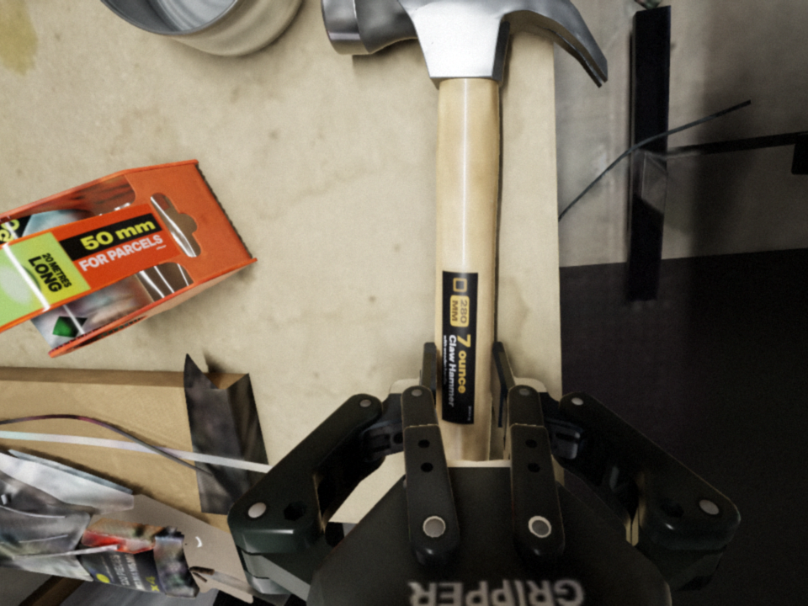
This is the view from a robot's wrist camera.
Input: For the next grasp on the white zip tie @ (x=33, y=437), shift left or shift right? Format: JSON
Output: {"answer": "left"}
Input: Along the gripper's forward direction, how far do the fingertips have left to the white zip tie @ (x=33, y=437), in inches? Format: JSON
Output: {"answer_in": 0.8}
